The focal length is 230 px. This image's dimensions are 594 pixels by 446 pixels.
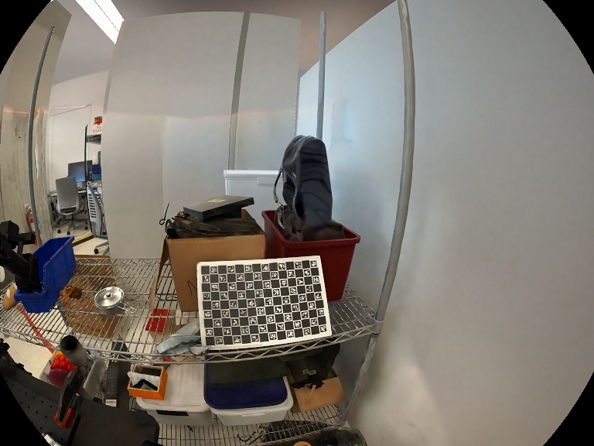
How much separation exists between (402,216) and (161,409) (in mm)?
992

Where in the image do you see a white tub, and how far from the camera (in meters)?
[267, 405], 0.612 meters

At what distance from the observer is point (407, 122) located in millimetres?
421

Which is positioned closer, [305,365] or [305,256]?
[305,256]

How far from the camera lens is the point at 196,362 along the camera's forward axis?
0.398 metres

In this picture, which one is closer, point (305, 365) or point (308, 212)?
point (308, 212)

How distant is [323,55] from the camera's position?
0.778 m

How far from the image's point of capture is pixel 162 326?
2.371 feet

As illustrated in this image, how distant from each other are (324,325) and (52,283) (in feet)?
2.695

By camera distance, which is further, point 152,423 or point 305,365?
point 305,365

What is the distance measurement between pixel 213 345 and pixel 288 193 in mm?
490

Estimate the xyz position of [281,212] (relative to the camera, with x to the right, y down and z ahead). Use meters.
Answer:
(-0.041, -0.028, 0.616)

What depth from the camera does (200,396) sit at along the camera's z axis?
0.631 metres

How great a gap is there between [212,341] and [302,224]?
357 mm

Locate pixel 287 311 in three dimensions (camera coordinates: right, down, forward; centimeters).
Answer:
(-2.2, 20.1, 49.2)

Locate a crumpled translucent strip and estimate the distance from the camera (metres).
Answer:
(180, 339), 0.397 metres

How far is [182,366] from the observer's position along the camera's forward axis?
0.752 meters

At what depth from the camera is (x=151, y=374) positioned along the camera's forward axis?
624mm

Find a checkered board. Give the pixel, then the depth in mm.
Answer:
[263, 293], 496 mm

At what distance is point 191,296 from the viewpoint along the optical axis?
526mm
